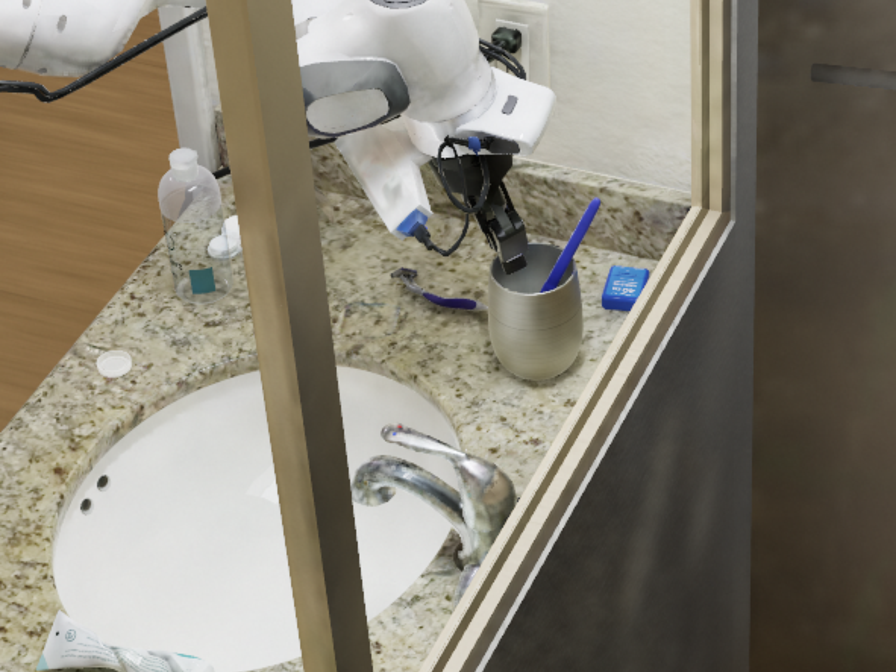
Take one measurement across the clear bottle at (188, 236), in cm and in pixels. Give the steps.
Physical span ≈ 5.8 cm
Endpoints: (165, 240), (225, 230)
Span in the image = sqrt((225 - 165)^2 + (240 - 230)^2) = 61 px
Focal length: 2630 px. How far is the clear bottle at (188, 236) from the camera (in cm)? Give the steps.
Depth = focal length * physical span / span in the image = 2630 * 5.8 / 61 = 250.1 cm
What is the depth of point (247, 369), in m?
2.48
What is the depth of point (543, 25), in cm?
245.4
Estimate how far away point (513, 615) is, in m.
2.06
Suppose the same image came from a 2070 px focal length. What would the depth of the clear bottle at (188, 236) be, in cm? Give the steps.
Depth = focal length * physical span / span in the image = 2070 * 5.8 / 61 = 196.8 cm
